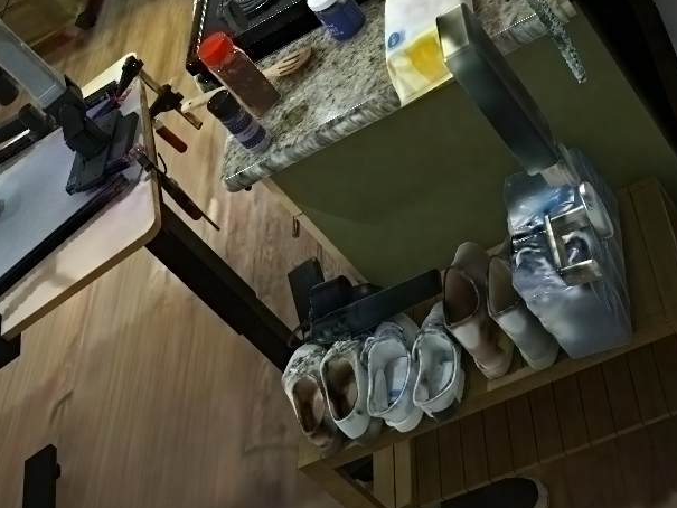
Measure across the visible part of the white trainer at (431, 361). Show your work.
Physical size ≈ 8.3 cm
Edges: (412, 361), (465, 361)
Apparent size = 465 - 412 = 53 px
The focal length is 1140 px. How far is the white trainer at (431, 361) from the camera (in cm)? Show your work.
Distance from the camera = focal length × physical size / apparent size = 1140 × 8.3 / 53 = 178.5 cm
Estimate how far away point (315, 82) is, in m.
1.851
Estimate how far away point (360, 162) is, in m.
1.846
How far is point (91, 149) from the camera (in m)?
2.107
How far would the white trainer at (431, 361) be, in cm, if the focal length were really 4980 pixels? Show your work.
Distance from the camera = focal length × physical size / apparent size = 4980 × 8.3 / 53 = 779.9 cm
